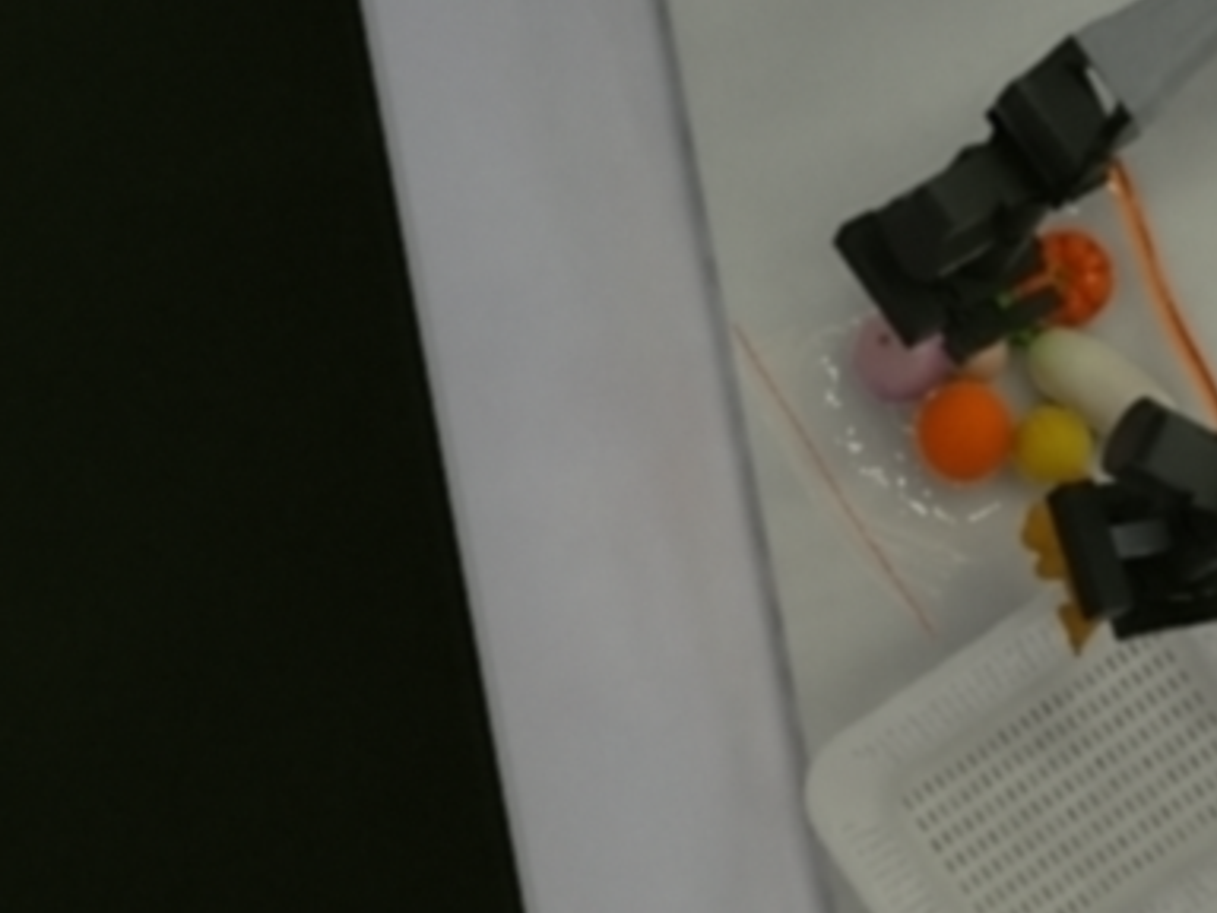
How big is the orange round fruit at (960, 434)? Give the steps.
Actual size ≈ 7.6 cm
Edges: (928, 467), (999, 396)
Size in pixels = sqrt((999 - 928)^2 + (467 - 396)^2) = 100 px
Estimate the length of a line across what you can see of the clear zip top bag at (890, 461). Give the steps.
Actual size ≈ 23.7 cm
Edges: (777, 333), (978, 560)
Size in pixels = sqrt((978 - 777)^2 + (560 - 333)^2) = 303 px
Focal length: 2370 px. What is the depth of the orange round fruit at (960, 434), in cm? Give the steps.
Depth = focal length * actual size / size in pixels = 2370 * 7.6 / 100 = 180.1 cm
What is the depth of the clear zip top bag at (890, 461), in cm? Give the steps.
Depth = focal length * actual size / size in pixels = 2370 * 23.7 / 303 = 185.4 cm
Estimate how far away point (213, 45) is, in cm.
271.7
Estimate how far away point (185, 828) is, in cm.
270.8
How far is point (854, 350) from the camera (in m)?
1.839
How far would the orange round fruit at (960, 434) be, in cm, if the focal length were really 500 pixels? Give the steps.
Depth = focal length * actual size / size in pixels = 500 * 7.6 / 100 = 38.0 cm
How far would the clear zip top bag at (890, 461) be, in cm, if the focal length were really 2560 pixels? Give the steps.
Depth = focal length * actual size / size in pixels = 2560 * 23.7 / 303 = 200.2 cm
